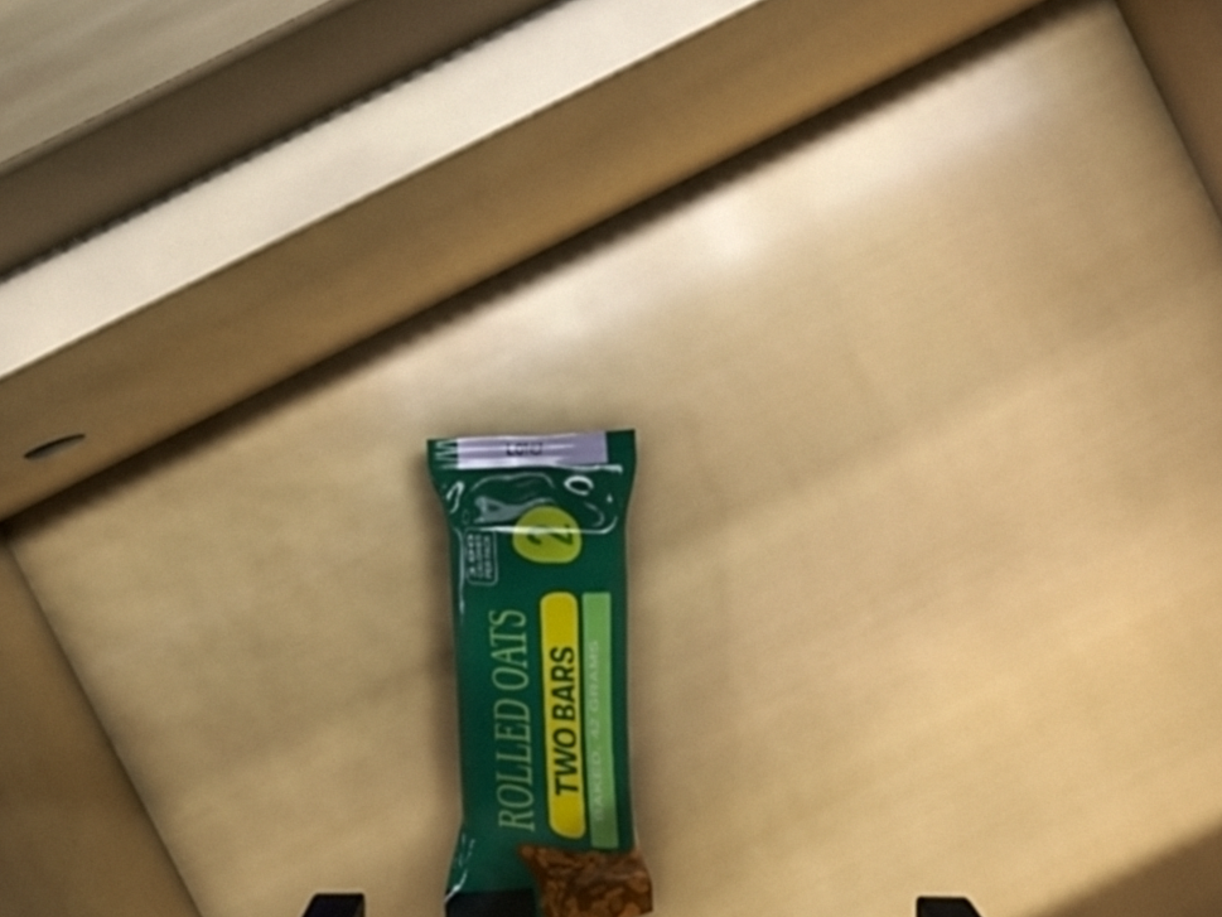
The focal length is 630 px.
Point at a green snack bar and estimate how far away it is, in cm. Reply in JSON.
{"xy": [575, 792], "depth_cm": 15.3}
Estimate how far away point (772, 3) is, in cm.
8.6
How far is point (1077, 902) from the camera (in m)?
0.18
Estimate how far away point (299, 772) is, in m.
0.17
